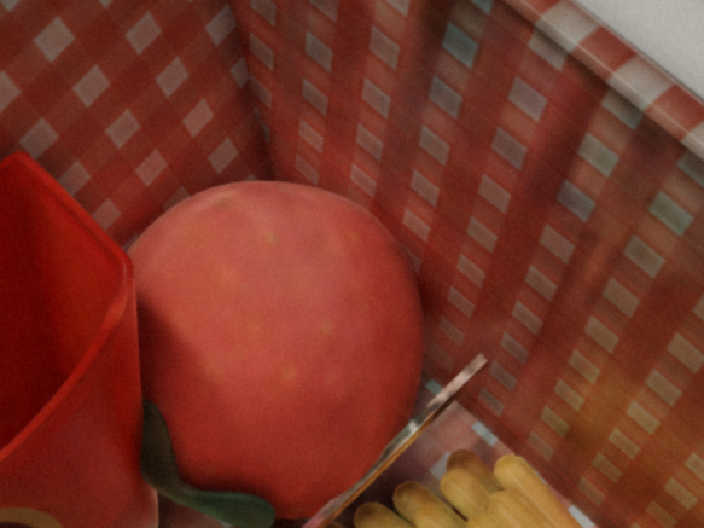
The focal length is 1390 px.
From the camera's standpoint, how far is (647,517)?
215 millimetres

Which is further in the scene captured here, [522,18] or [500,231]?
[500,231]

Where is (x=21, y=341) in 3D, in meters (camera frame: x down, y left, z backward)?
(0.012, 0.051, -0.211)

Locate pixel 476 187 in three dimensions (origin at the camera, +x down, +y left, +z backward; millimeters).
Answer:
(-10, -17, -188)

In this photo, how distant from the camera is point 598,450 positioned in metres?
0.212

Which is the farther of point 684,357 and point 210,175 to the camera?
point 210,175

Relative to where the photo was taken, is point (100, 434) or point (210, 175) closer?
point (100, 434)

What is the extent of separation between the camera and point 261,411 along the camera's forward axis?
0.643ft

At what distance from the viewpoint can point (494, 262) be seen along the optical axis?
198 millimetres

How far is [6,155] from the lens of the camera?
0.631ft

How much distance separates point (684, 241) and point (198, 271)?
0.068 meters

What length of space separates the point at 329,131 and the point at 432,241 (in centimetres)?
2.3

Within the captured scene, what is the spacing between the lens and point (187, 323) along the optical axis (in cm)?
19.5

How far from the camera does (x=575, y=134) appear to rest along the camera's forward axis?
0.542 feet

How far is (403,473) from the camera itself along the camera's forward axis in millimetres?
237

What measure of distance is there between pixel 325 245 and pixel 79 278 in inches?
1.41

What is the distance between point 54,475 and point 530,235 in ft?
0.236

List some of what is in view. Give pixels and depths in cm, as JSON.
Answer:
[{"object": "red plush fruit", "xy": [312, 301], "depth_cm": 19.6}]
